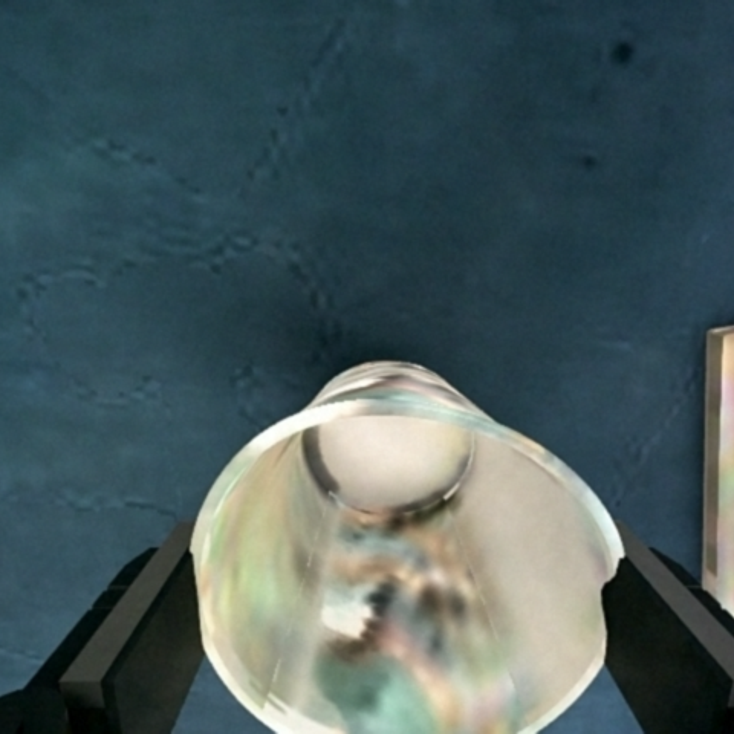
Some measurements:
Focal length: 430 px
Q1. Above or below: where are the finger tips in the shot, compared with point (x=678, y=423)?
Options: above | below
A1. below

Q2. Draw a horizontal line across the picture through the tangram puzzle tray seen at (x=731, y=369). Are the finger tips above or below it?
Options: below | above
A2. below

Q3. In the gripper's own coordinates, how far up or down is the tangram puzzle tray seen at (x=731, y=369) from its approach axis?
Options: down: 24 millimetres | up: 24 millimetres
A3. up: 24 millimetres

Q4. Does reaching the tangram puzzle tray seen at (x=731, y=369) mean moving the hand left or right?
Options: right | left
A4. right

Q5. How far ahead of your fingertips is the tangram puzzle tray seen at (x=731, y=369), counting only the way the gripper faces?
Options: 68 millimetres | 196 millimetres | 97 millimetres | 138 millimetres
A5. 68 millimetres

